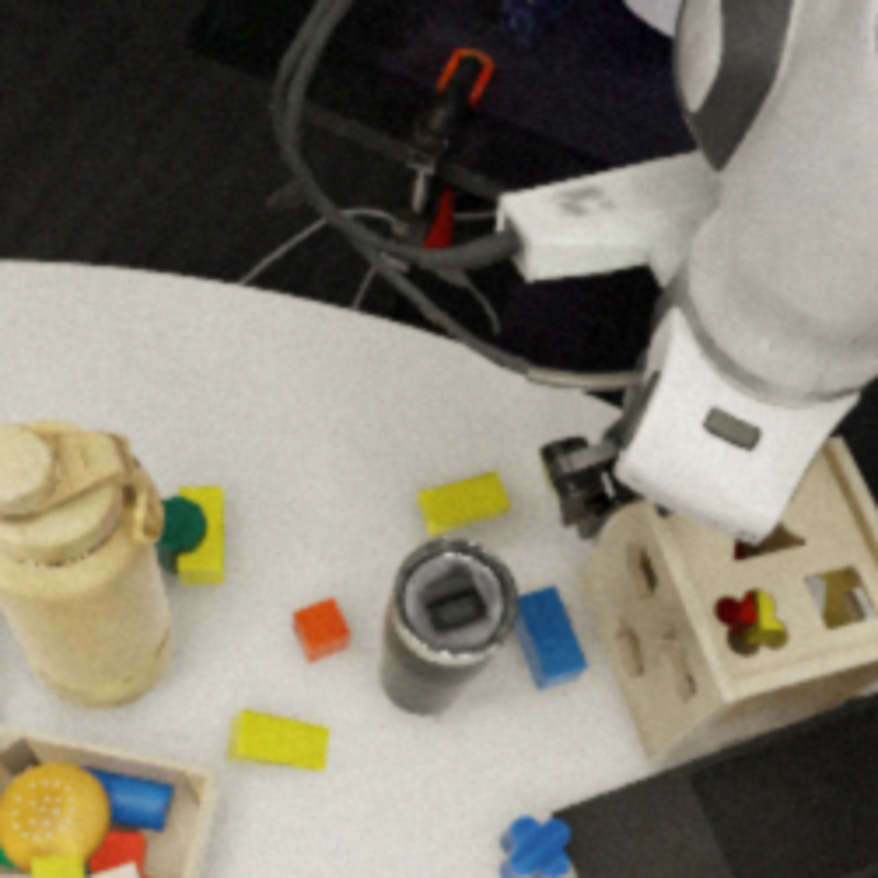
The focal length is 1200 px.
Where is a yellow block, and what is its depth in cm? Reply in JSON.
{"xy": [470, 498], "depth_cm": 83.9}
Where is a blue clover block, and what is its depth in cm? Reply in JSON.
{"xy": [533, 862], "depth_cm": 71.7}
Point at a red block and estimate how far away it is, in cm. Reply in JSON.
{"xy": [334, 634], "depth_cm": 77.3}
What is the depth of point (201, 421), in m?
0.859
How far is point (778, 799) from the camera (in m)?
0.776
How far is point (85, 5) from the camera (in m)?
1.916
